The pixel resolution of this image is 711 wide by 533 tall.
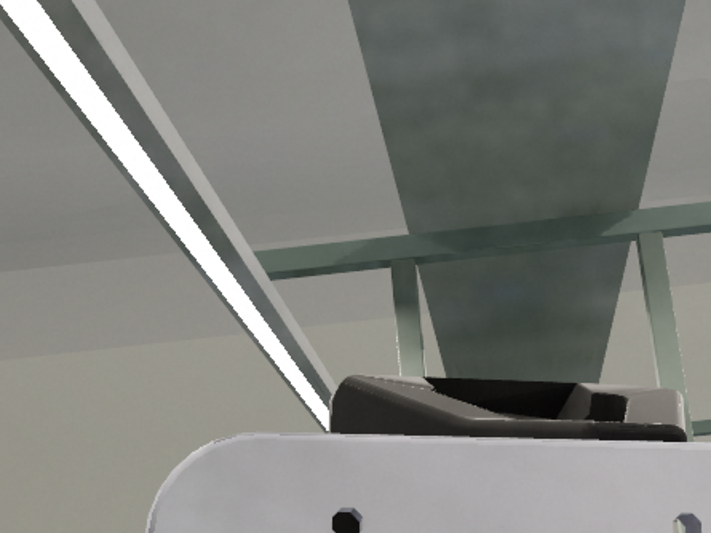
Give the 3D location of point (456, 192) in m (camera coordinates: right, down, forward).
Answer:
(0.146, -0.107, 1.946)

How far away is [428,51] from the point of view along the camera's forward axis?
152.0 centimetres

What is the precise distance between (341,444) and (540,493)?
0.03 meters

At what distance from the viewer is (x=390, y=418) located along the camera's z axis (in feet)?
0.75

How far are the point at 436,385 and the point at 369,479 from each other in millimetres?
80

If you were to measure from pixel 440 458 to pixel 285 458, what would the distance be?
0.065ft

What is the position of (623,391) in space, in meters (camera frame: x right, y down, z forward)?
(0.050, 0.023, 0.248)

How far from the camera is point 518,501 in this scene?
172 mm

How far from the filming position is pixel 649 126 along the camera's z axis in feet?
5.79

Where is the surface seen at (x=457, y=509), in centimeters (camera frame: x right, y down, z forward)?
(1.3, 3.1, 17.1)

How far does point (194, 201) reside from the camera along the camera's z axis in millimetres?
1695

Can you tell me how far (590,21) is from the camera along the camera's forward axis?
1474mm

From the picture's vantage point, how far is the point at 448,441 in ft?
0.57

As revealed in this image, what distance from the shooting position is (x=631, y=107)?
1.70m

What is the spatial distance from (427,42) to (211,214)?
40.2 cm

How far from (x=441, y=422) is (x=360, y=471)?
0.04 metres

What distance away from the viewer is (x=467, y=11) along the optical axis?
143.7 centimetres
